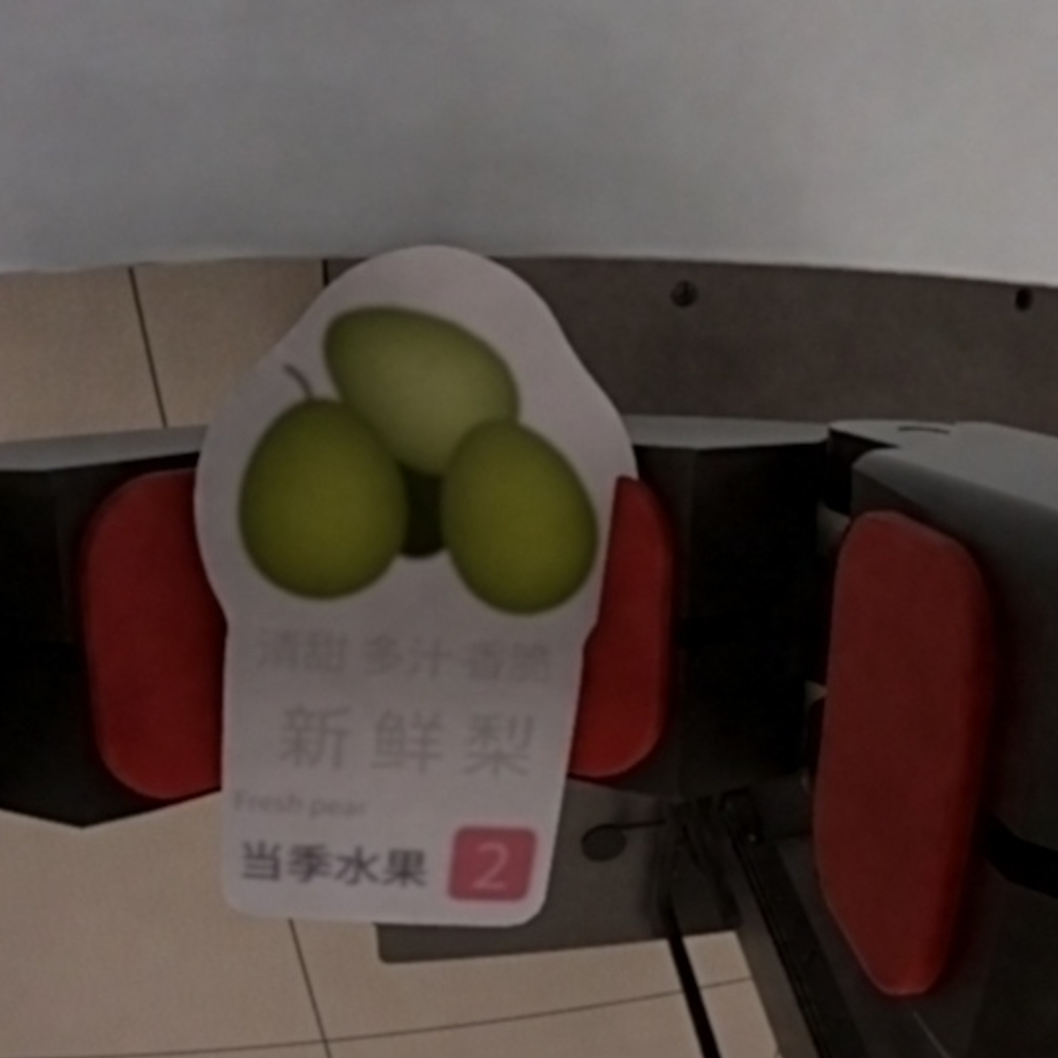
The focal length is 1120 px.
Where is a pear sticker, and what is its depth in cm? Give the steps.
Location: (366, 771)
Endpoints: (208, 576), (599, 591)
Apparent size = √((599 - 208)² + (591 - 576)²) = 391 px
Physical size ≈ 4.0 cm
Distance = focal length · physical size / apparent size = 1120 · 4.0 / 391 = 11.5 cm
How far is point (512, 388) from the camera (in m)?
0.106
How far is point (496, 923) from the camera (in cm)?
12.6
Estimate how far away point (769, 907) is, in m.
0.496
